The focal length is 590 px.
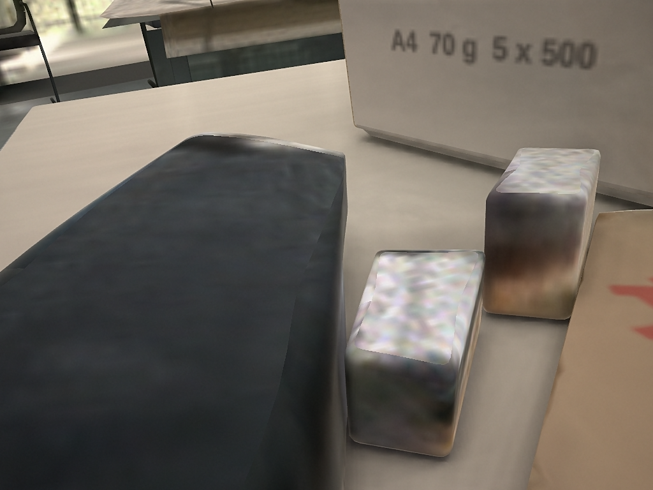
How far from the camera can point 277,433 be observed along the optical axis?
0.107 meters

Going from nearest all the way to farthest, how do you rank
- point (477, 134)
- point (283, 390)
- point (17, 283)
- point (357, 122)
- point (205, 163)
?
point (283, 390), point (17, 283), point (205, 163), point (477, 134), point (357, 122)

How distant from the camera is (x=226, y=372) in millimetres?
123

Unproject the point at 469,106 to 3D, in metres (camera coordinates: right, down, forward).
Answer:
(0.074, -0.072, 0.304)

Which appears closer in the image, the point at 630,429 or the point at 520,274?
the point at 630,429

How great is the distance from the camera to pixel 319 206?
0.654ft

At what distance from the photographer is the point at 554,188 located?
182 mm

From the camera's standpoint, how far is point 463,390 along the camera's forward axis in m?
0.161

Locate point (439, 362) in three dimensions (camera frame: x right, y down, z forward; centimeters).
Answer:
(2.7, 2.8, 13.9)

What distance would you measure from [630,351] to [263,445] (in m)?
0.107

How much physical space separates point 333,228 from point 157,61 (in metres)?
1.724

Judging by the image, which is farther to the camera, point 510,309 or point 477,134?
point 477,134

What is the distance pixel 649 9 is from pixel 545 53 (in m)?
0.046

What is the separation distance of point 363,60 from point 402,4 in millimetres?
47

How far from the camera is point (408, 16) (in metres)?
0.313

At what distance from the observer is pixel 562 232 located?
7.03 inches

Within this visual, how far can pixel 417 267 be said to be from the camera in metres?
0.175
